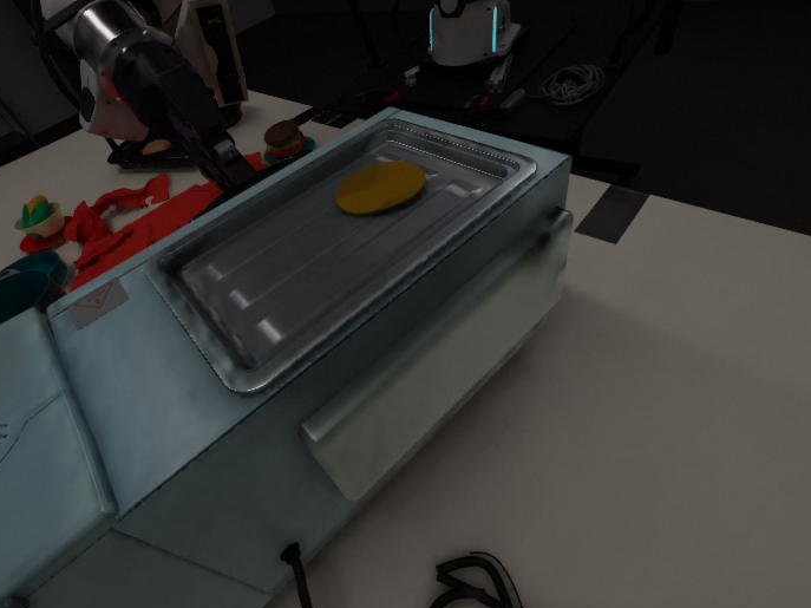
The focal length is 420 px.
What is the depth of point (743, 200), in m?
1.57
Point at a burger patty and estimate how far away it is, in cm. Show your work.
Pixel: (274, 132)
Edges: (264, 141), (296, 125)
Apparent span = √((296 - 264)² + (141 - 125)²) = 36 px
True span ≈ 6.6 cm
Depth = focal length × true span / apparent span = 420 × 6.6 / 36 = 77.0 cm
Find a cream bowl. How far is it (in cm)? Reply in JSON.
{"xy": [52, 224], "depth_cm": 73.6}
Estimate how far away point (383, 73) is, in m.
1.07
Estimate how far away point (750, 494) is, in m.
0.30
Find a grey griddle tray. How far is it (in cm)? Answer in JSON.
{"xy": [250, 305], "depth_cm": 24.5}
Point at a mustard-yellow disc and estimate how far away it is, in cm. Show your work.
Pixel: (384, 183)
Edges: (335, 201), (423, 172)
Apparent span = √((423 - 335)² + (201 - 172)²) = 93 px
True span ≈ 6.7 cm
Depth = focal length × true span / apparent span = 420 × 6.7 / 93 = 30.3 cm
